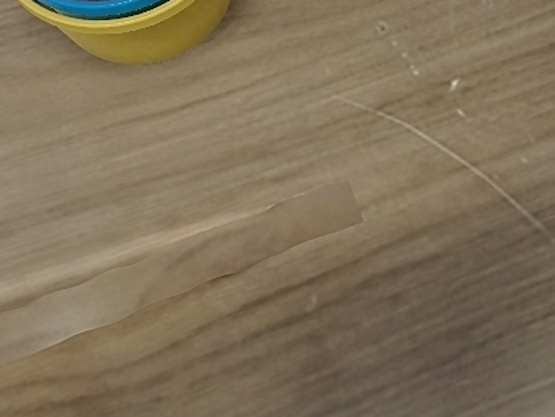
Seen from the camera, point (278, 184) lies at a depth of 28.5 cm.
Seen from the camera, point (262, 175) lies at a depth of 28.6 cm.
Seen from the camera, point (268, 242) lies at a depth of 27.9 cm.
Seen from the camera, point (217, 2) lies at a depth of 28.9 cm.
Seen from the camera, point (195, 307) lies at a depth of 27.7 cm.
